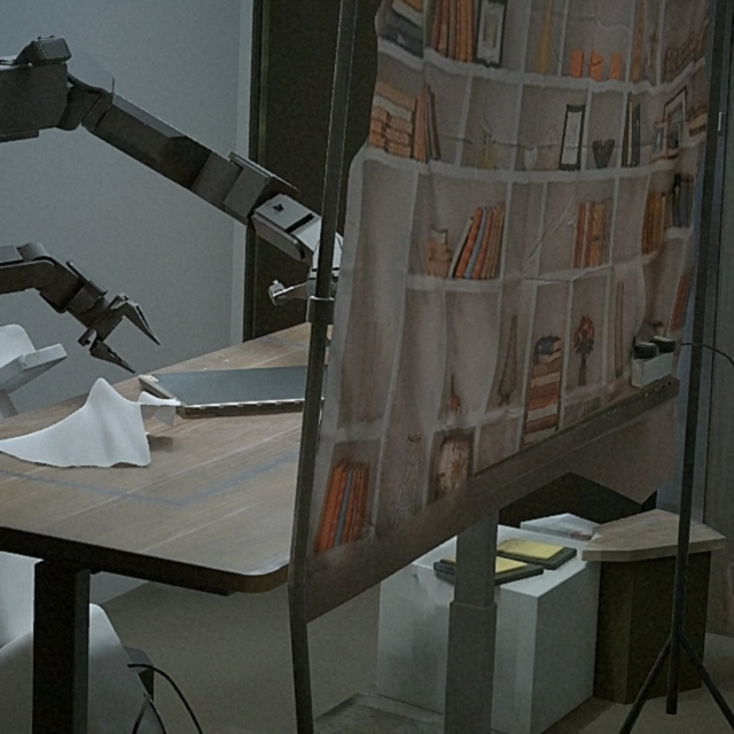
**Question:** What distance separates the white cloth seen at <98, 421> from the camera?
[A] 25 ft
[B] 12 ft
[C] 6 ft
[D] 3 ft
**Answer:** B

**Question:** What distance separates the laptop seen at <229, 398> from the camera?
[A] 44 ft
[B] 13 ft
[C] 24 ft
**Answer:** B

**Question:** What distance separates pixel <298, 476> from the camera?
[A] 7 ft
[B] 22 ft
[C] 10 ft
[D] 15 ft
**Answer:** C

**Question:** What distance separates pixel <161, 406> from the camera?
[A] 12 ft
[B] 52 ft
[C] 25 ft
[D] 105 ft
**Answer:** A

